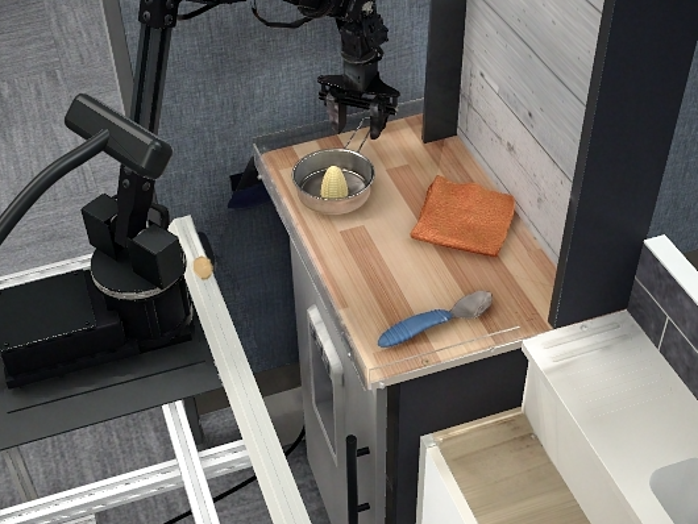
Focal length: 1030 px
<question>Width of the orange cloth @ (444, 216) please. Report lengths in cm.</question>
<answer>9.9 cm</answer>
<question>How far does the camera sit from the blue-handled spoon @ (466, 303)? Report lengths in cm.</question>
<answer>106.6 cm</answer>
